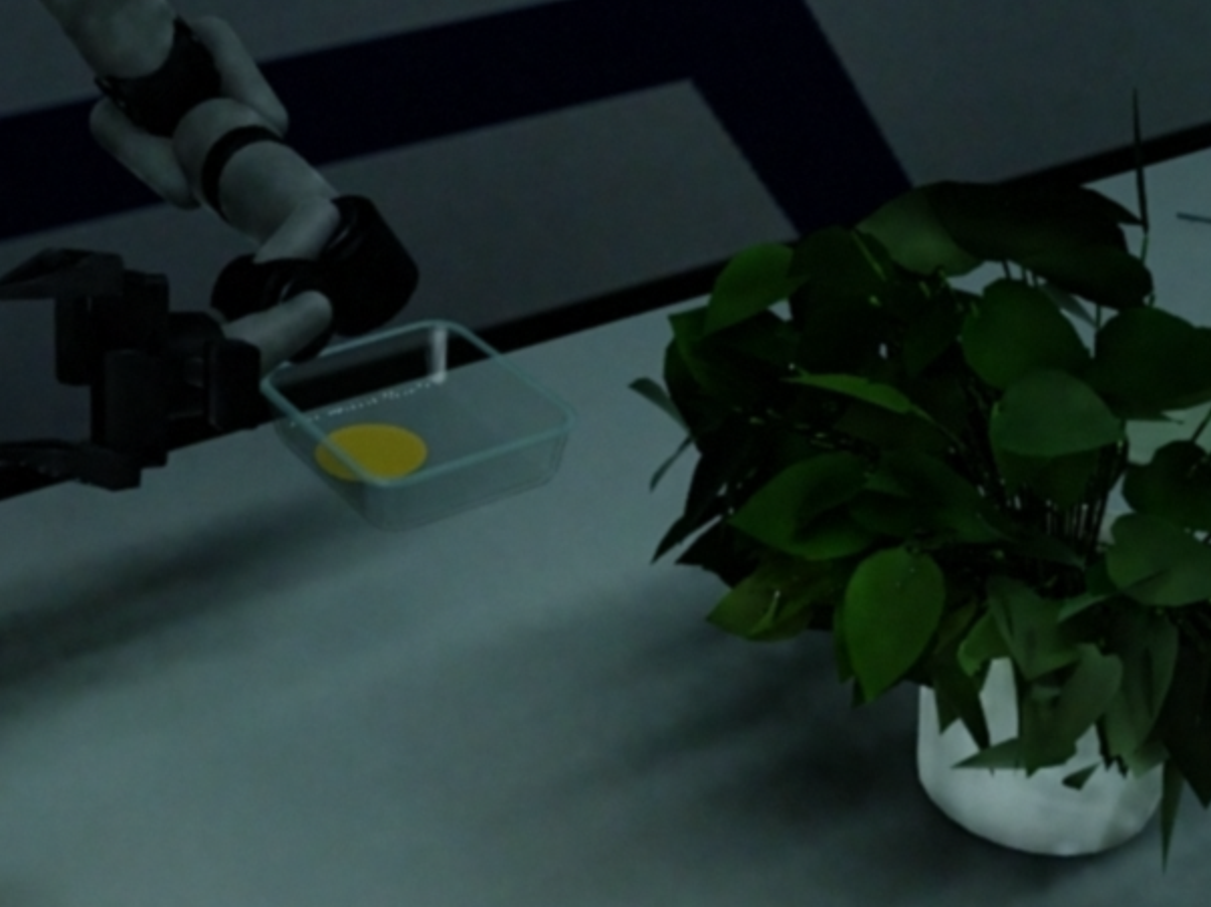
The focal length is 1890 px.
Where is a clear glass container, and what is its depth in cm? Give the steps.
Position in the image: (415, 395)
Endpoints: (303, 460), (537, 382)
Apparent size = √((537 - 303)² + (460 - 382)²) = 247 px
Physical size ≈ 17.5 cm
Distance = focal length × physical size / apparent size = 1890 × 17.5 / 247 = 133.9 cm
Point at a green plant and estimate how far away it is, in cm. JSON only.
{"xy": [855, 493], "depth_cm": 84.8}
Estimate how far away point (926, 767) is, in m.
1.047
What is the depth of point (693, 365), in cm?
100.8
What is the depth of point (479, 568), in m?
1.237
